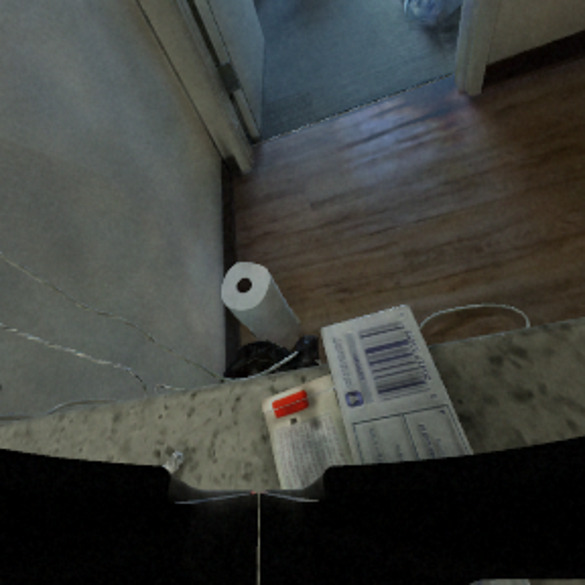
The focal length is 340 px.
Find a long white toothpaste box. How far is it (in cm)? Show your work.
Position in the image: (376, 370)
Edge pixels: (339, 405), (440, 379)
Size in pixels = sqrt((440 - 339)^2 + (405 - 379)^2) = 104 px
True size: about 3.4 cm
Distance = focal length * true size / size in pixels = 340 * 3.4 / 104 = 11.1 cm
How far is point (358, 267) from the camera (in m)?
1.143
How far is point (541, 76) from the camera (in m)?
1.266
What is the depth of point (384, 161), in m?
1.322
